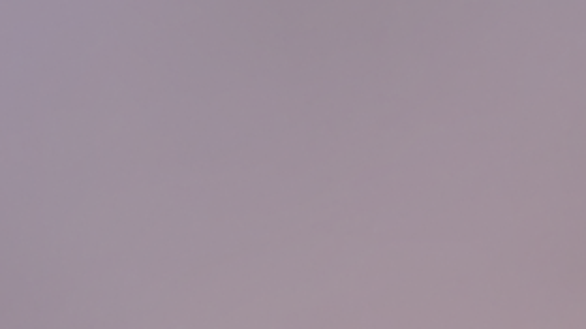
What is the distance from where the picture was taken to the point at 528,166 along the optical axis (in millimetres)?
1315

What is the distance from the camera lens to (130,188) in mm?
1267

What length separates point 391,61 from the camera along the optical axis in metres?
1.275

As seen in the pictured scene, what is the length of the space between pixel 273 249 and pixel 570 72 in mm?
101

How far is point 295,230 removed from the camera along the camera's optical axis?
1297 millimetres

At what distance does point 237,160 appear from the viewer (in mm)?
1276

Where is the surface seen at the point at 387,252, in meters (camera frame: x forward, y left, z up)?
(1.315, -0.028, -0.026)

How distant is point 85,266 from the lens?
1277 millimetres

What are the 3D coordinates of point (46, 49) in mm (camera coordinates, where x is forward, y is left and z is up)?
(1230, 68, 32)

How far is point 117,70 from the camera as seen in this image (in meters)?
1.243

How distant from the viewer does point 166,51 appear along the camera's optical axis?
1.245m

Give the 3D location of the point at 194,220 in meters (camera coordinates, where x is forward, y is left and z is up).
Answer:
(1.282, 0.028, -0.016)

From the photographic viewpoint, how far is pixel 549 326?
1.354 meters
